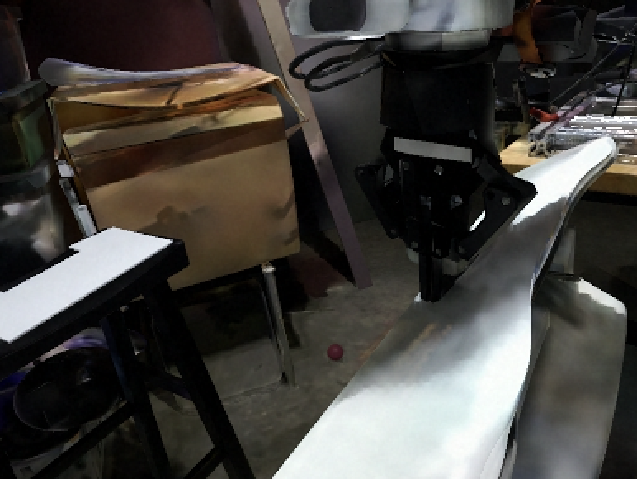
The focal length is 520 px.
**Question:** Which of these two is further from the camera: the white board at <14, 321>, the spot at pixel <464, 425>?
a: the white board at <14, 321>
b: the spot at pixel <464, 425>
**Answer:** a

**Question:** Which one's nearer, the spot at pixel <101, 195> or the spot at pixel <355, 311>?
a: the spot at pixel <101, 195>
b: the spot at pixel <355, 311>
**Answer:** a

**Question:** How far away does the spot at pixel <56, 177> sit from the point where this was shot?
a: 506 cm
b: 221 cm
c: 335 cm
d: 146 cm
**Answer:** d

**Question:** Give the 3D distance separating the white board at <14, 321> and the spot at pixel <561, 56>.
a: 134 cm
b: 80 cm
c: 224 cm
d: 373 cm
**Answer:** b

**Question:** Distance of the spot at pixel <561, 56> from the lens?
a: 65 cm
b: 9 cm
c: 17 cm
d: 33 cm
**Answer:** d

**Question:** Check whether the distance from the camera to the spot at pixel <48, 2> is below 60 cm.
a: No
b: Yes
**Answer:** a

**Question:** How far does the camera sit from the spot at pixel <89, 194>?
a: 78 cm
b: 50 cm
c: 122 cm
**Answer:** c

